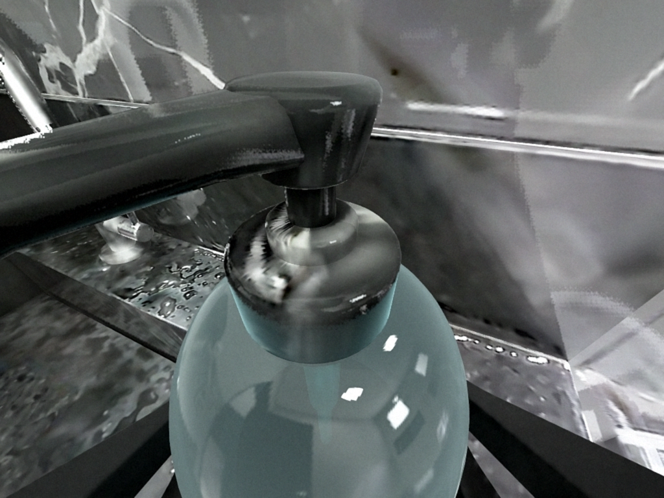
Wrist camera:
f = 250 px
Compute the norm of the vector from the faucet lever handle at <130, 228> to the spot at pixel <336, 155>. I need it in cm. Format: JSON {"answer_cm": 30.3}
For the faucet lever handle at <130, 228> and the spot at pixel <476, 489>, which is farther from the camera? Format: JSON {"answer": "faucet lever handle at <130, 228>"}
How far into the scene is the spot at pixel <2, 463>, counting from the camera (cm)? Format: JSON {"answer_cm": 23.5}
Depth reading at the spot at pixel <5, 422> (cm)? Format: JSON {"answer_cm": 26.0}
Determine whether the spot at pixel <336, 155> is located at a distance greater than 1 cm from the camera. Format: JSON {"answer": true}
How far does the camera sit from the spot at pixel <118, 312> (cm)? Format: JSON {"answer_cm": 27.8}
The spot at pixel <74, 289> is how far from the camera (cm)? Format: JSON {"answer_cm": 29.8}
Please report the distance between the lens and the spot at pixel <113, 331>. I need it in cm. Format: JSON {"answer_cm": 34.0}
